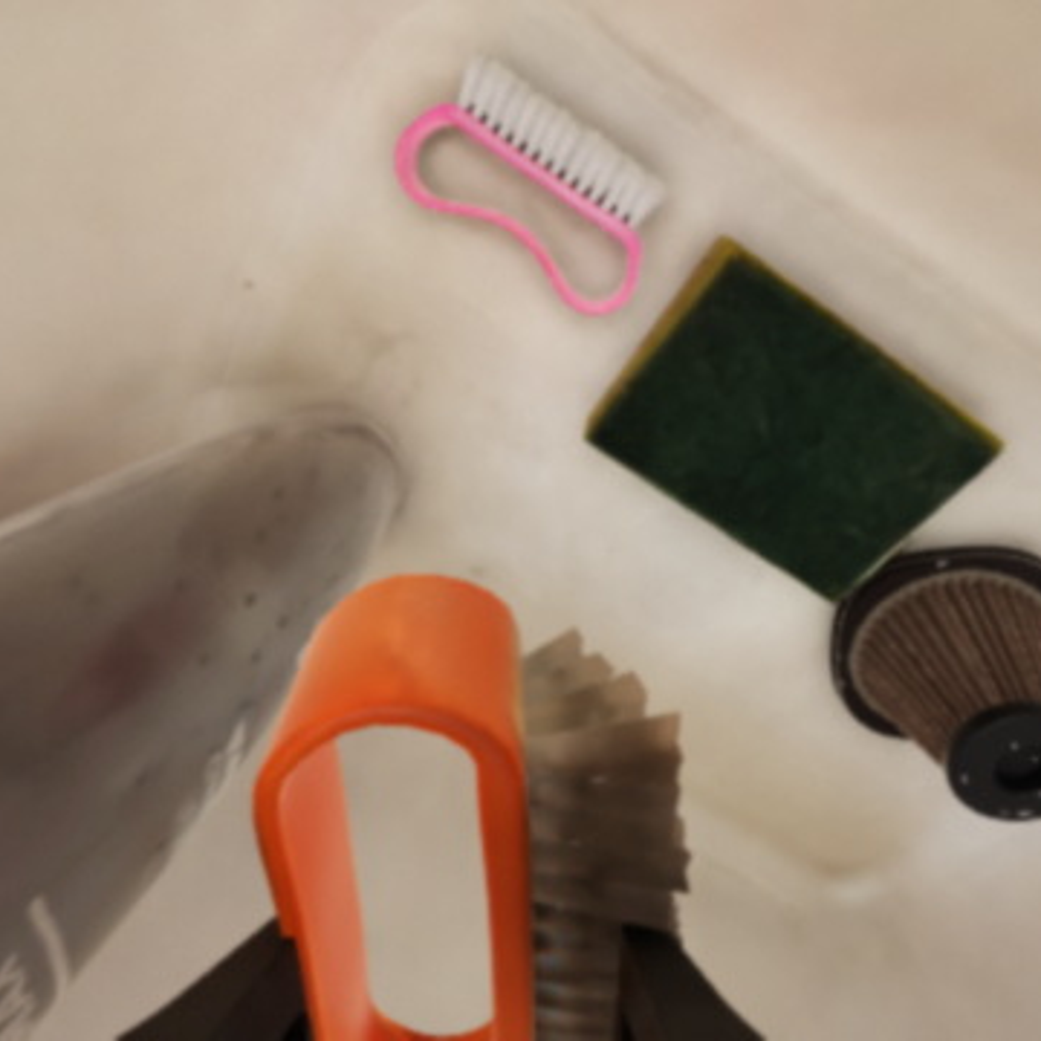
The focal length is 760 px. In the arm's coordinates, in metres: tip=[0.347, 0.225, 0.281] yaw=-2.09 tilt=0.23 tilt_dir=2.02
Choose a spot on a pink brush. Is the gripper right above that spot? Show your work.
Pink brush: pixel (530, 148)
Going straight down, the gripper lands at: (578, 435)
Error right in the image: about -0.015 m
Error up in the image: about 0.099 m
Image right, in the arm's axes = (cos(yaw), sin(yaw)) = (cos(-2.09), sin(-2.09)) = (-0.496, -0.868)
Image up, in the arm's axes = (-sin(yaw), cos(yaw)) = (0.868, -0.496)
Move = error right * image right + error up * image up = -0.015 * (-0.496, -0.868) + 0.099 * (0.868, -0.496) = (0.093, -0.036) m
Target = tip + move = (0.347, 0.225) + (0.093, -0.036) = (0.440, 0.189) m
Length of the move = sqrt(0.093^2 + (-0.036)^2) = 0.100 m
Lined up (within 0.02 m)? 0.100 >= 0.02, so no
